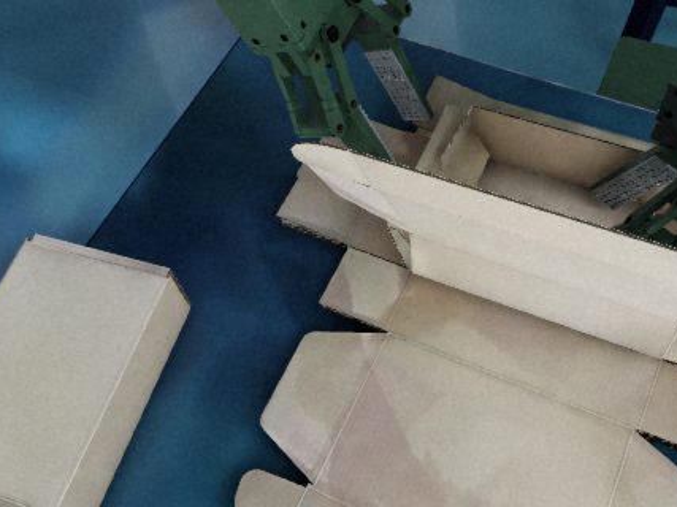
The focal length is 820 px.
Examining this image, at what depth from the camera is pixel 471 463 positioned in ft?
1.66

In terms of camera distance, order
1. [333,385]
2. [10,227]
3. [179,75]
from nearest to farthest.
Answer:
[333,385] < [10,227] < [179,75]

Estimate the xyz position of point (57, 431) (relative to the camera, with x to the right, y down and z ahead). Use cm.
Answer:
(-17.5, 11.1, 50.4)

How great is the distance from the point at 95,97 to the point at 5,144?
0.21 meters

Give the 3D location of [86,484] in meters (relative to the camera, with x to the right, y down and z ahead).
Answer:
(-0.158, 0.144, 0.507)

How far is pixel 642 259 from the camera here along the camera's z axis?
0.36m

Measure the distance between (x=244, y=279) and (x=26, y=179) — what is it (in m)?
1.20

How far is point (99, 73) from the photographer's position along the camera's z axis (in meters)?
1.78

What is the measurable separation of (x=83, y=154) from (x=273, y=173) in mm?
1131

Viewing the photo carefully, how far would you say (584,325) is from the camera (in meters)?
0.53

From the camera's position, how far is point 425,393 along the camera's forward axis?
533mm

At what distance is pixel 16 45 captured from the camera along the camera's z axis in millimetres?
1857

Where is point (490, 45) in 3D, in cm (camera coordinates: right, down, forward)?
(31.3, -42.9, 169.0)

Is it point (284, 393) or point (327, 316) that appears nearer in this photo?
point (284, 393)

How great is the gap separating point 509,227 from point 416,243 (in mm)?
150

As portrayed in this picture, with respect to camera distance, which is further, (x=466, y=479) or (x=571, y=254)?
(x=466, y=479)

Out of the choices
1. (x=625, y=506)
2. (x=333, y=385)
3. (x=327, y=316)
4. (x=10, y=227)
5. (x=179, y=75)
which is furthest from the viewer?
(x=179, y=75)

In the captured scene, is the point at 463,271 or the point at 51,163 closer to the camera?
the point at 463,271

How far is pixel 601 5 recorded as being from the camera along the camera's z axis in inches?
67.27

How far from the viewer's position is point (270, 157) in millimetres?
661

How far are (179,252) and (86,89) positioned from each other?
1264 mm

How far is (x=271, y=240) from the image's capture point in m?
0.62

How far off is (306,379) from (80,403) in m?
0.15
